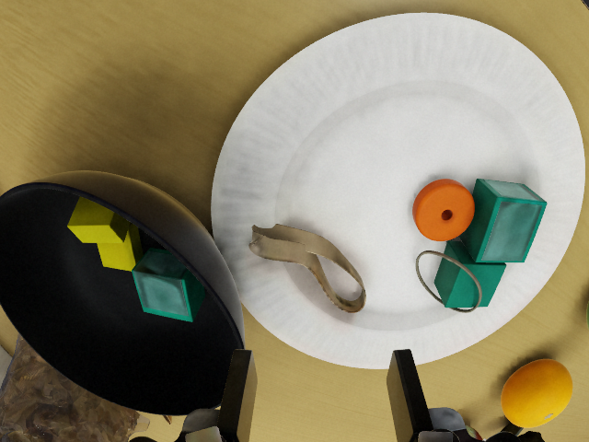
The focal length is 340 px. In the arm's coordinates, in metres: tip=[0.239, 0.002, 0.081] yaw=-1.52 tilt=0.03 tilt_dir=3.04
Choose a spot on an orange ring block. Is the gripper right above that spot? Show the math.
Orange ring block: at (433, 214)
Spot straight below the gripper: (319, 248)
Error right in the image ≈ 0.062 m
Error up in the image ≈ 0.030 m
Image right, in the arm's axes = (cos(yaw), sin(yaw)) = (cos(-1.52), sin(-1.52)) = (0.051, -0.999)
Image up, in the arm's axes = (-sin(yaw), cos(yaw)) = (0.999, 0.051)
Move = error right * image right + error up * image up = 0.062 * (0.051, -0.999) + 0.030 * (0.999, 0.051) = (0.033, -0.060) m
New position = tip + move = (0.239, 0.002) + (0.033, -0.060) = (0.272, -0.058) m
Distance to move = sqrt(0.033^2 + (-0.060)^2) = 0.068 m
Lined up (within 0.02 m)? 0.068 >= 0.02, so no
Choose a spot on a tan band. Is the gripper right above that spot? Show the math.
Tan band: at (272, 239)
Spot straight below the gripper: (319, 248)
Error right in the image ≈ -0.025 m
Error up in the image ≈ 0.017 m
Image right, in the arm's axes = (cos(yaw), sin(yaw)) = (cos(-1.52), sin(-1.52)) = (0.051, -0.999)
Image up, in the arm's axes = (-sin(yaw), cos(yaw)) = (0.999, 0.051)
Move = error right * image right + error up * image up = -0.025 * (0.051, -0.999) + 0.017 * (0.999, 0.051) = (0.016, 0.026) m
New position = tip + move = (0.239, 0.002) + (0.016, 0.026) = (0.255, 0.028) m
Distance to move = sqrt(0.016^2 + 0.026^2) = 0.031 m
Lined up (within 0.02 m)? 0.031 >= 0.02, so no
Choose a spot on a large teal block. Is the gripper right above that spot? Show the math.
Large teal block: at (512, 235)
Spot straight below the gripper: (319, 248)
Error right in the image ≈ 0.105 m
Error up in the image ≈ 0.026 m
Image right, in the arm's axes = (cos(yaw), sin(yaw)) = (cos(-1.52), sin(-1.52)) = (0.051, -0.999)
Image up, in the arm's axes = (-sin(yaw), cos(yaw)) = (0.999, 0.051)
Move = error right * image right + error up * image up = 0.105 * (0.051, -0.999) + 0.026 * (0.999, 0.051) = (0.031, -0.104) m
New position = tip + move = (0.239, 0.002) + (0.031, -0.104) = (0.270, -0.102) m
Distance to move = sqrt(0.031^2 + (-0.104)^2) = 0.109 m
Lined up (within 0.02 m)? 0.109 >= 0.02, so no
